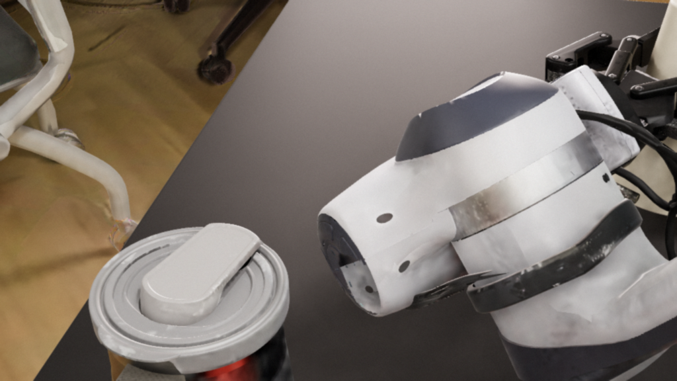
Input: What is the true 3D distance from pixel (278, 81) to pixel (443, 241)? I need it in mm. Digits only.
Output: 501
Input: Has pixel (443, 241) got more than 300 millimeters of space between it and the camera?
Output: yes
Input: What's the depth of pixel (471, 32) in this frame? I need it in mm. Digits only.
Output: 1195
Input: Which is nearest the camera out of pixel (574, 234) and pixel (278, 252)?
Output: pixel (574, 234)
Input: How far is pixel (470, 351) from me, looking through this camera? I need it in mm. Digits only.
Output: 816
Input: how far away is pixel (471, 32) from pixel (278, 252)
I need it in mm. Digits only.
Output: 387
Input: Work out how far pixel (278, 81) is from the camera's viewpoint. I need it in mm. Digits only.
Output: 1135
